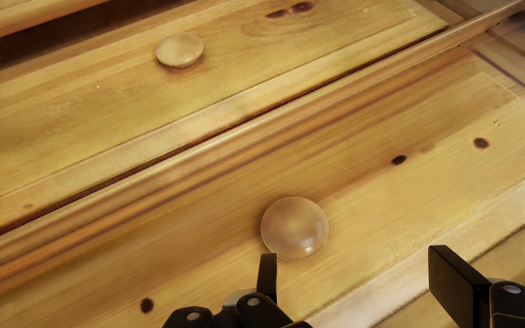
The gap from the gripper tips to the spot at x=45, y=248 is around 9.2 in.
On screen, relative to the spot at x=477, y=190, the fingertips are lower.
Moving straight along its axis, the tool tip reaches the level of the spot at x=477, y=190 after 4.3 in.
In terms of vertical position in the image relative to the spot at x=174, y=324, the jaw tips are further up.
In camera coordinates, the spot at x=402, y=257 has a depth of 9.4 in.
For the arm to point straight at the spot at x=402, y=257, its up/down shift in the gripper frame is 1.2 in down.
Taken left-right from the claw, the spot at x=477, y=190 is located 4.5 in to the right.
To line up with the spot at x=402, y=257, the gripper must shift right.
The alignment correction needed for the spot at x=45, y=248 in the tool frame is 8.3 in to the left and 1.4 in down.
